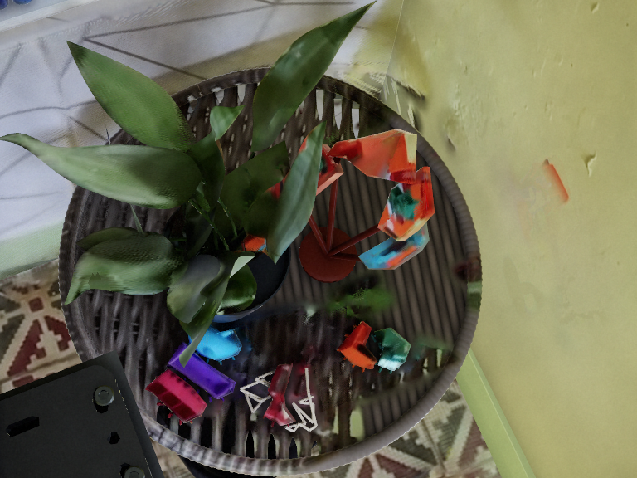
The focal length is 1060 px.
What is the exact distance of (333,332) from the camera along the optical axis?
128.2 cm

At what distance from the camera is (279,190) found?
1.050 metres

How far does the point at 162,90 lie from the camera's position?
104.7 centimetres

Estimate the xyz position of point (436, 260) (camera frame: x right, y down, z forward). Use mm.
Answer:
(148, 28, 1326)

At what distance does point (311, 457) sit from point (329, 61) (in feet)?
1.555

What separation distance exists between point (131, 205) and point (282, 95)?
0.189 metres

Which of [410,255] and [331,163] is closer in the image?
[331,163]

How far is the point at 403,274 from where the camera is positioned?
51.80 inches

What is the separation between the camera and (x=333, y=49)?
1.015 meters

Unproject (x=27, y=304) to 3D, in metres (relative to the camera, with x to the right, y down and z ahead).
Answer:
(-0.482, 0.108, 1.753)

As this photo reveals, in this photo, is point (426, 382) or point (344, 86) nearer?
point (426, 382)

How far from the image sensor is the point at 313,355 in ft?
4.168

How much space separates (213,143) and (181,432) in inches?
20.90

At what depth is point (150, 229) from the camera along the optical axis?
4.259 ft

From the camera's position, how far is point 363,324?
1.267 metres

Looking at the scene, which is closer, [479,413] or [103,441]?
[103,441]

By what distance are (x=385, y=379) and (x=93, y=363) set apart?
807 mm
